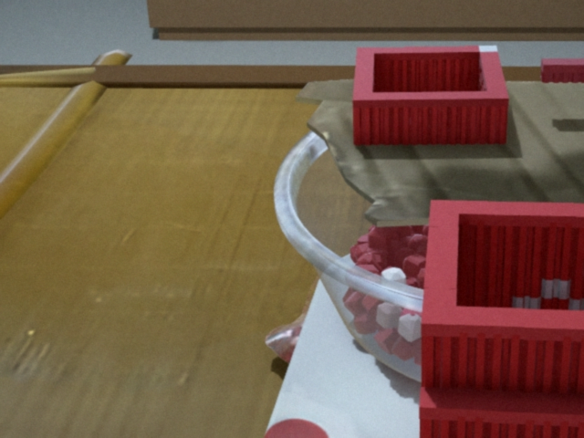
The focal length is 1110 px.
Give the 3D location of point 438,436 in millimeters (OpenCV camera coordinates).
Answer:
(31, 46, 232)

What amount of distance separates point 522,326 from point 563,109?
221mm

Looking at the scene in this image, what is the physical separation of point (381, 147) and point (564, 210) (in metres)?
0.14

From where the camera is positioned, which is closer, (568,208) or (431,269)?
(431,269)

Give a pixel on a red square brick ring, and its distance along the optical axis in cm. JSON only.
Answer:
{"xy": [461, 78], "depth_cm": 44.2}

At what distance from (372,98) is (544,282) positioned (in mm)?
142

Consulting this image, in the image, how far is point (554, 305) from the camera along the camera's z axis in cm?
27.7

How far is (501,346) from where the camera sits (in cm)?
22.6

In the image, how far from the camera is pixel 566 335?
223mm

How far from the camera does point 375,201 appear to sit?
0.37m

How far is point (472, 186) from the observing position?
1.225ft

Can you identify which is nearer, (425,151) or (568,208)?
(568,208)

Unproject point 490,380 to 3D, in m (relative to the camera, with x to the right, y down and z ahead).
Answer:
(0.041, 0.034, 0.231)

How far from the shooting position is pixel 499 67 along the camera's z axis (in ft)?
1.37

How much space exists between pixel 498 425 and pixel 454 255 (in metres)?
0.04

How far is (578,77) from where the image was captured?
412mm

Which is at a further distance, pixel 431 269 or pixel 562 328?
pixel 431 269

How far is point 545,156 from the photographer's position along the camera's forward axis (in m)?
0.39
